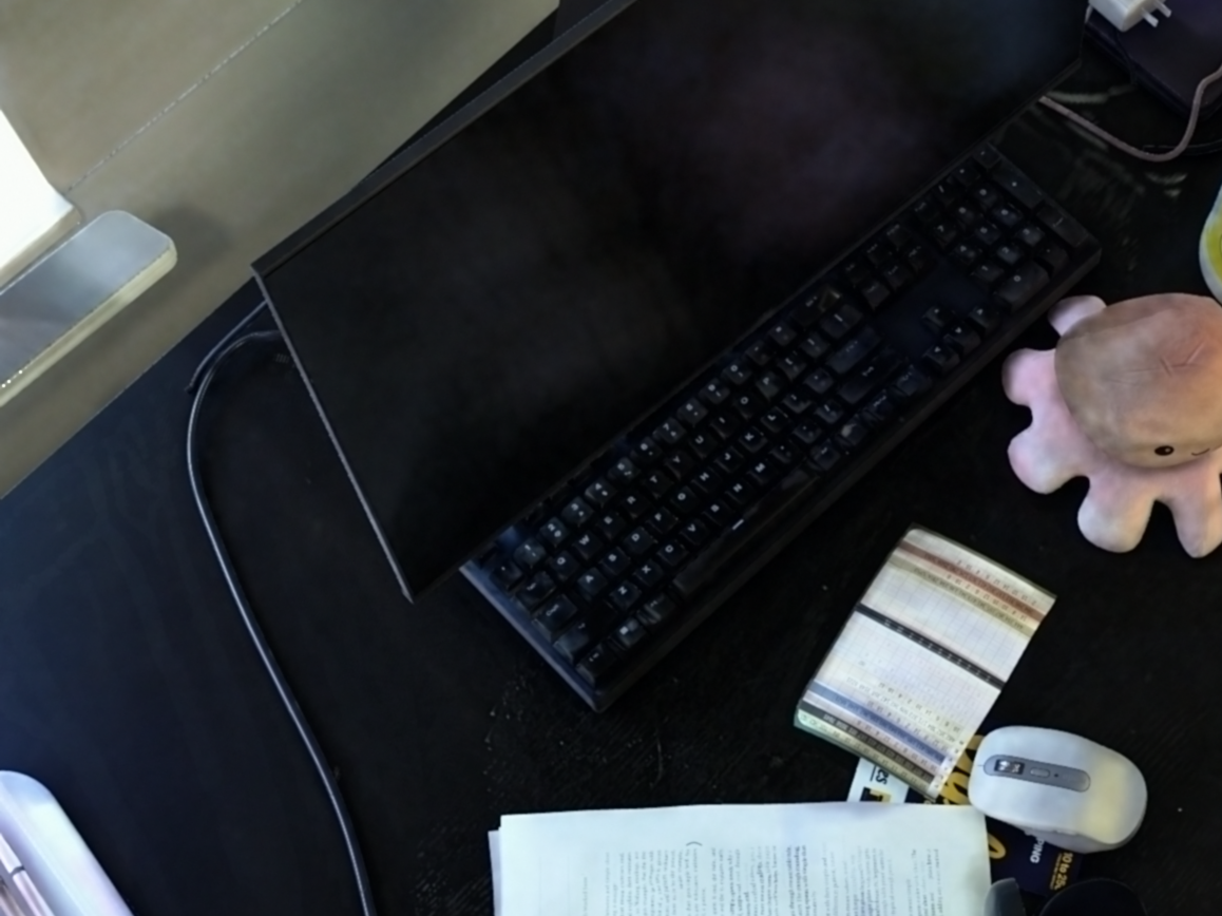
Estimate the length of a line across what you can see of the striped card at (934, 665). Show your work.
True size: about 9.9 cm
Opposite edges: (849, 615), (993, 701)
Size in the image = sqrt((993 - 849)^2 + (701 - 615)^2) = 168 px
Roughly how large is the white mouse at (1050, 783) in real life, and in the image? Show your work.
True size: about 9.8 cm
Opposite edges: (976, 754), (1141, 820)
Size in the image = sqrt((1141 - 976)^2 + (820 - 754)^2) = 178 px
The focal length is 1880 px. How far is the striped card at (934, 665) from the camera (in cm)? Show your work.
Distance from the camera = focal length * true size / size in the image = 1880 * 9.9 / 168 = 110.8 cm
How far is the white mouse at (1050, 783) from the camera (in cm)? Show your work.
Distance from the camera = focal length * true size / size in the image = 1880 * 9.8 / 178 = 103.5 cm
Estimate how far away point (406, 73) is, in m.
1.435
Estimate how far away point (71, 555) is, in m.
1.174
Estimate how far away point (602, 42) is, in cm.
82.2
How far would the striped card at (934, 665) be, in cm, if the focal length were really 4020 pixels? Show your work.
Distance from the camera = focal length * true size / size in the image = 4020 * 9.9 / 168 = 236.9 cm
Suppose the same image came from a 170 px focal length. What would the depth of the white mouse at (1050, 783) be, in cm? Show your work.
Distance from the camera = focal length * true size / size in the image = 170 * 9.8 / 178 = 9.4 cm
